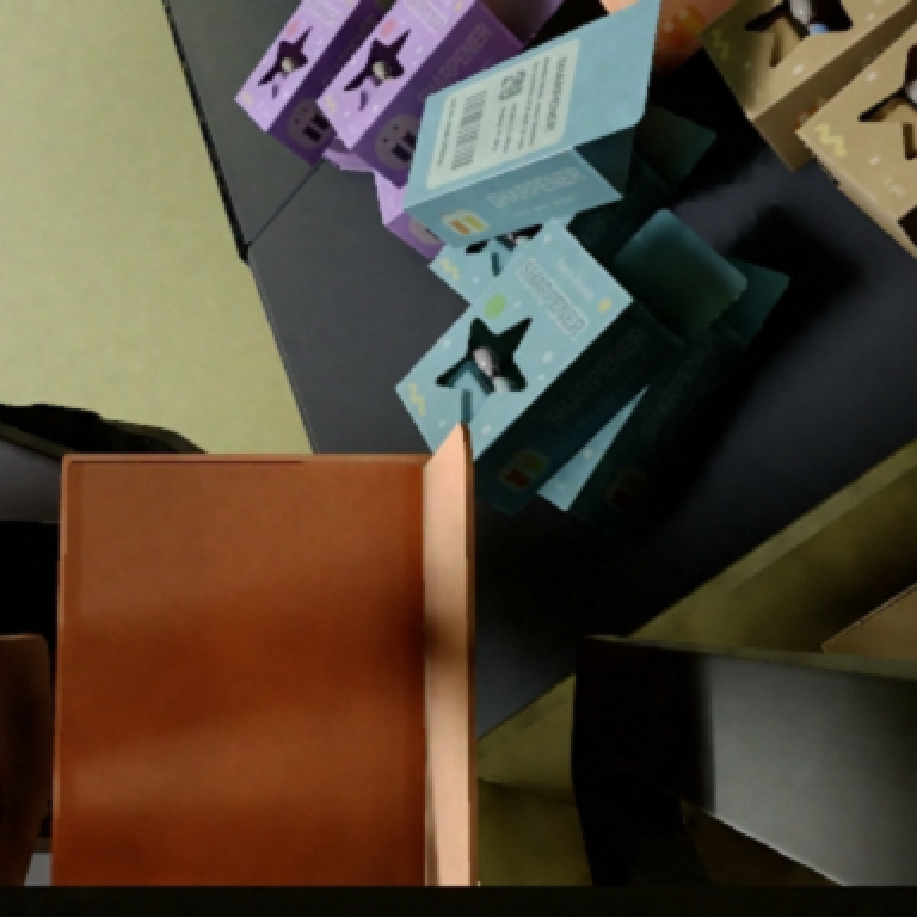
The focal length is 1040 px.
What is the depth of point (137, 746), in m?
0.09
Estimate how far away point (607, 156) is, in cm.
34.9
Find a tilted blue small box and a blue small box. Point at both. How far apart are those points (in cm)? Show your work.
Tilted blue small box: at (574, 139), depth ≈ 33.4 cm
Blue small box: at (524, 423), depth ≈ 31.1 cm
Difference in the image plane ≈ 9.4 cm
Depth difference = 33.4 − 31.1 = 2.3 cm
Straight-line distance = √(difference in the image plane² + depth difference²) = √(9.4² + 2.3²) = 9.7 cm
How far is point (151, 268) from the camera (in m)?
1.73
